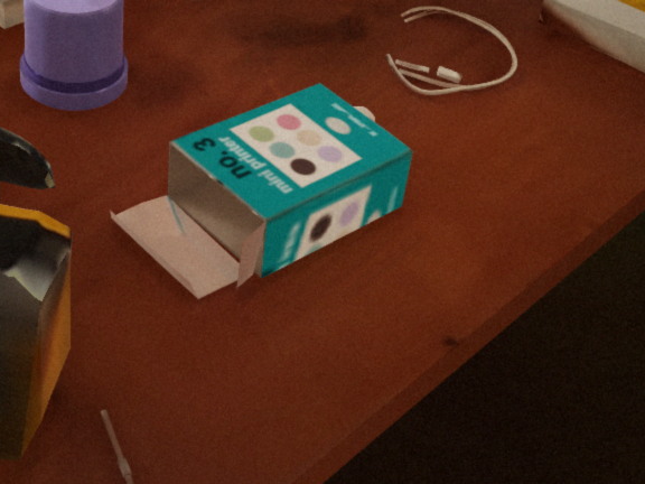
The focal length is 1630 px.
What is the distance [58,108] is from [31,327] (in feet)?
1.163

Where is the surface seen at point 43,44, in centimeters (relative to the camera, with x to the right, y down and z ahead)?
(-18.9, -13.4, 110.5)

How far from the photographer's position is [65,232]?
0.838 m

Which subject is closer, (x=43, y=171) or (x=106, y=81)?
(x=43, y=171)

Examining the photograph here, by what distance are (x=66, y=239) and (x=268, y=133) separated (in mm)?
253

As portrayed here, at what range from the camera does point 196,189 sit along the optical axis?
107.7 cm

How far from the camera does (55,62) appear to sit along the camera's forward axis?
1.110 metres

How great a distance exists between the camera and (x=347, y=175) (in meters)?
1.031

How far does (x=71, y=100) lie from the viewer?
1124 millimetres

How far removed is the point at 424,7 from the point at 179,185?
0.300m

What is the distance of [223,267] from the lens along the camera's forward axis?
1.020 meters

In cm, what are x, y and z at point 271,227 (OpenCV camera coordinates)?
(-3.1, -0.9, 99.4)

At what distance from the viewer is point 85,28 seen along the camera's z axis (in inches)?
43.05

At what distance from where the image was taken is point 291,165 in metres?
1.033

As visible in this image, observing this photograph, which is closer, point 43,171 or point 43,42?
point 43,171

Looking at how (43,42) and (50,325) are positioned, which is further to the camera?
(43,42)

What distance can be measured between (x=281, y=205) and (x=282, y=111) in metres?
0.100
